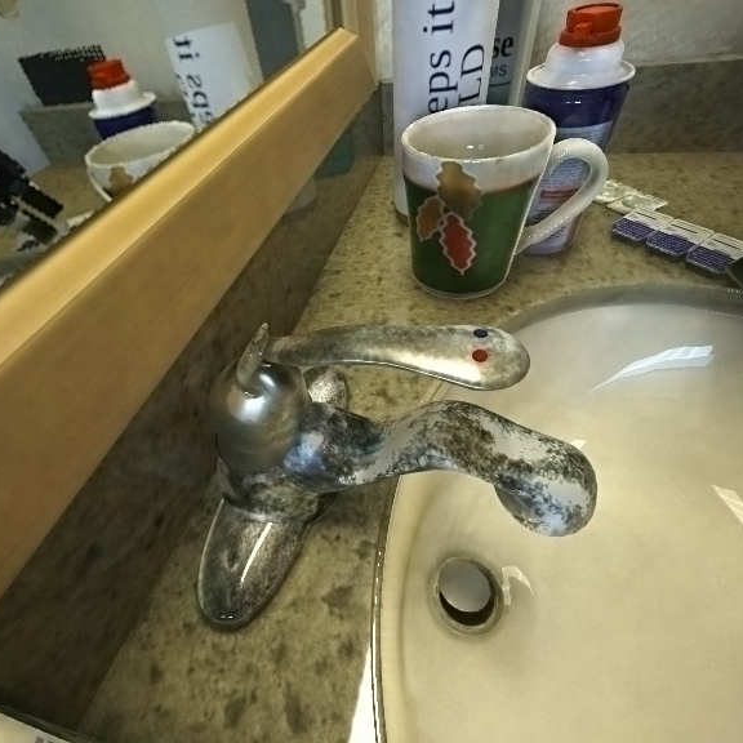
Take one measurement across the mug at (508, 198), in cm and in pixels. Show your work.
Physical size ≈ 12.4 cm
Edges: (407, 208), (601, 190)
Size in the image = √((601 − 407)² + (208 − 190)²) = 195 px
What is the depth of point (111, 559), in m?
0.168
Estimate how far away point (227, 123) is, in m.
0.217
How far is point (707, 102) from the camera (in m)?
0.375
